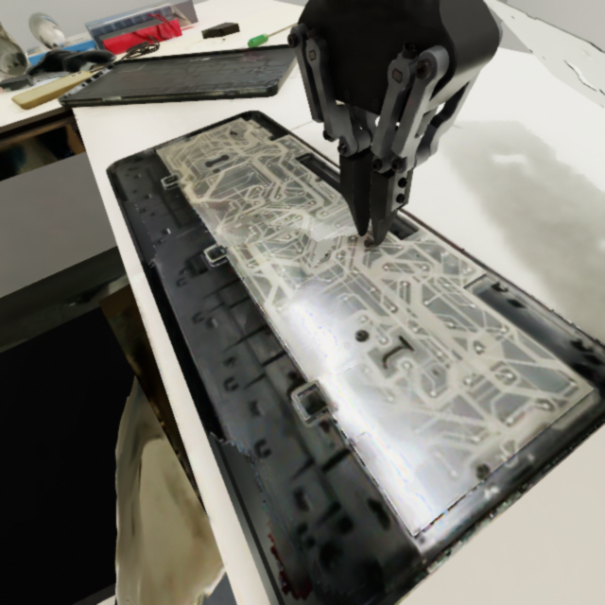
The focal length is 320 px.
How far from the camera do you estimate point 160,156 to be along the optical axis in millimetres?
371

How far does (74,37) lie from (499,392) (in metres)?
1.234

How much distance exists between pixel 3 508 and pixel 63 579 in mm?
143

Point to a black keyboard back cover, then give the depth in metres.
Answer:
[160, 86], 0.556 metres

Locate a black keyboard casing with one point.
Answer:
(210, 320)

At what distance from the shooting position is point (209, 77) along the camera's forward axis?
549 mm

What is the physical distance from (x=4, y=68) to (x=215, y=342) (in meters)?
0.973

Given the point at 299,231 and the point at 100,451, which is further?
the point at 100,451

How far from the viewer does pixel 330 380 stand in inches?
6.97

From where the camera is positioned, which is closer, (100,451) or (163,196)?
(163,196)

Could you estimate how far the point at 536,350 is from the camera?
17.2 centimetres

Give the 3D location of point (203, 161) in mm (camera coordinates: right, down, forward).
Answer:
(-107, -153, 350)

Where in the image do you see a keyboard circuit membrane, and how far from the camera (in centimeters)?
[432, 381], 16.9 centimeters

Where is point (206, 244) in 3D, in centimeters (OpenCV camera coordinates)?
(-8.0, -4.8, 26.9)

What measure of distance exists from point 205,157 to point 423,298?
0.285 meters

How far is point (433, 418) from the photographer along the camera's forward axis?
0.158 metres

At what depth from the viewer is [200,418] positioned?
0.173 m

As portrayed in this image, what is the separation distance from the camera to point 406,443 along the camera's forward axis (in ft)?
0.500

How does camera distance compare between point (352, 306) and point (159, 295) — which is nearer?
point (352, 306)

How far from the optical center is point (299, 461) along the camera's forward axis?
0.158m
